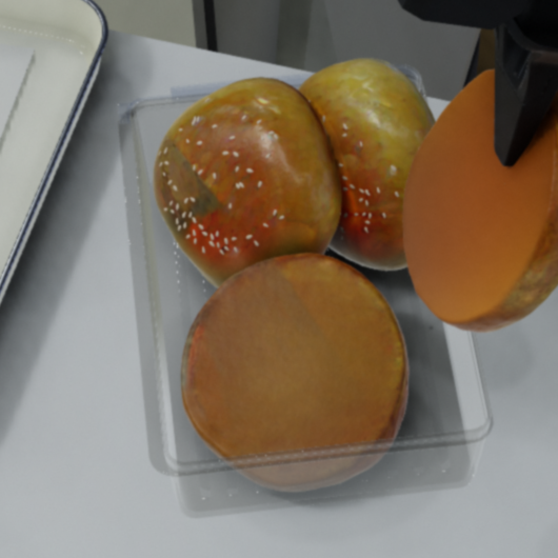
Measured from the camera, the point at 181,362 is 0.85 metres away.
Between the plain hamburger bun at 467,253 and the cream baking tray at 38,154, the one that lies farther from the camera is the cream baking tray.
Measured from the camera, the point at 542,544 is 0.83 metres away.
The 3D distance between the plain hamburger bun at 467,253 and the point at 340,51 comes to 0.89 metres.
Measured in 3D, the distance from the point at 257,0 to the point at 181,362 is 0.74 metres.
Of the brown sesame hamburger bun at 208,173 and the point at 423,71, the one in front from the camera's view is the brown sesame hamburger bun at 208,173.
